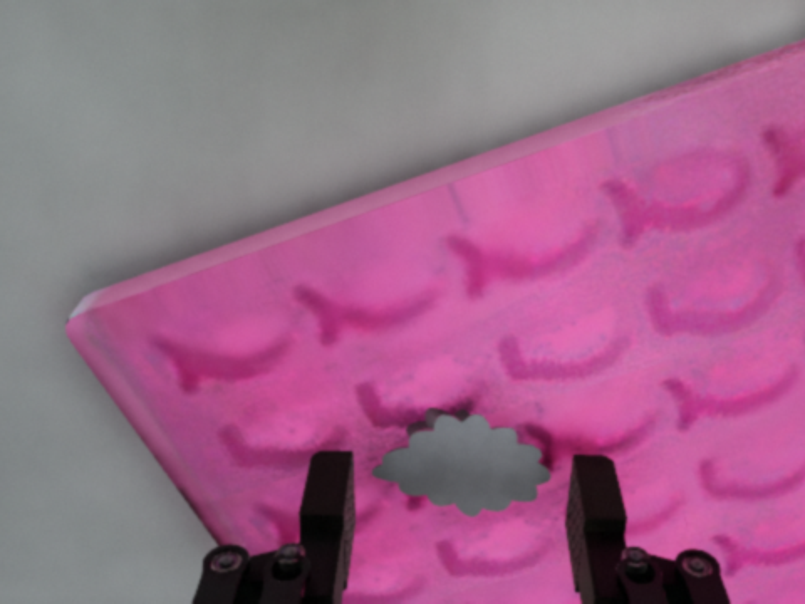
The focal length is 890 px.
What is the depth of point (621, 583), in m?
0.145
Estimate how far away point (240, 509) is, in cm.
19.3
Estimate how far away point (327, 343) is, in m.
0.173
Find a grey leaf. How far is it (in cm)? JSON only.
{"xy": [458, 455], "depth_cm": 18.0}
